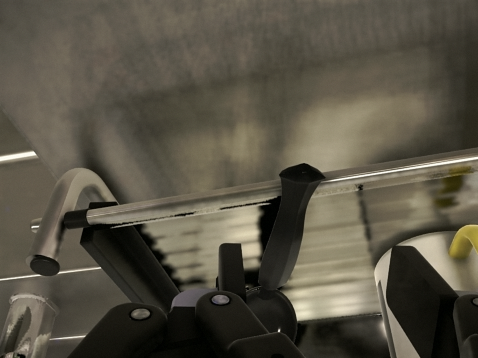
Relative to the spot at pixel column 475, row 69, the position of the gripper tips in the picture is lower.
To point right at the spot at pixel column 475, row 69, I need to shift 4.5 in to the right and 2.3 in up.
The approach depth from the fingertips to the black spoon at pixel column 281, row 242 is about 4.1 in.
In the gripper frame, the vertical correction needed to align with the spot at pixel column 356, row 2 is 3.7 in up.
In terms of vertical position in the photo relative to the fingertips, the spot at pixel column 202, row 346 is further down.
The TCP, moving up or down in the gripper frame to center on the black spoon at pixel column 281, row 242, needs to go 1.4 in down.
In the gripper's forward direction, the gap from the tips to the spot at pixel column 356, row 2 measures 4.3 in.
